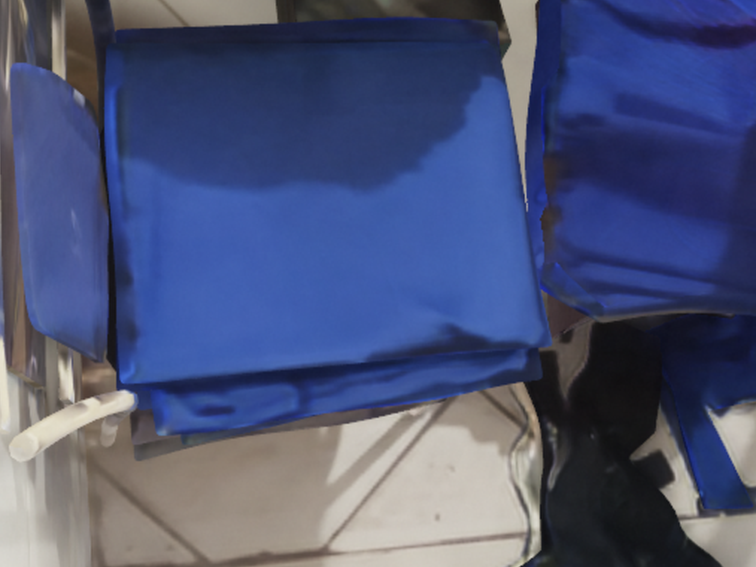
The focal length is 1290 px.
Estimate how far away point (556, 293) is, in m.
1.432
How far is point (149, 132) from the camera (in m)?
1.086
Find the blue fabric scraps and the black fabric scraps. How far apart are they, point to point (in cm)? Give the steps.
Blue fabric scraps: at (701, 367), depth: about 174.3 cm
Black fabric scraps: at (619, 534), depth: about 168.2 cm
Offset across the image: about 24.6 cm
Depth offset = 174.3 - 168.2 = 6.1 cm
Distance = sqrt(offset across the image^2 + depth offset^2) = sqrt(24.6^2 + 6.1^2) = 25.3 cm
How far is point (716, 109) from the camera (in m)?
1.379
